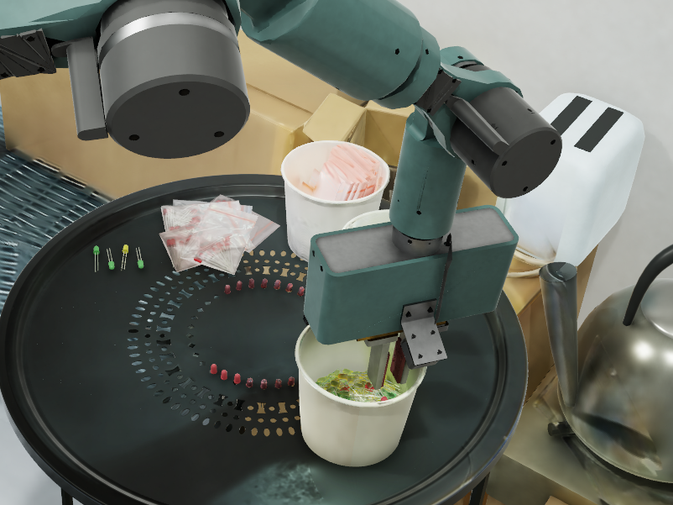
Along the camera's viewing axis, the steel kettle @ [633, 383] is 126.2 cm out.
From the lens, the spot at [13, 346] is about 102.5 cm away.
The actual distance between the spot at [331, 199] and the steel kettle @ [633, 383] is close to 39.4 cm.
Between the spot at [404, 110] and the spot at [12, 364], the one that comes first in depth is the spot at [12, 364].
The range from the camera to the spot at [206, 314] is 109.6 cm.
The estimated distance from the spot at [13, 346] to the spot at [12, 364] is 2.2 cm.
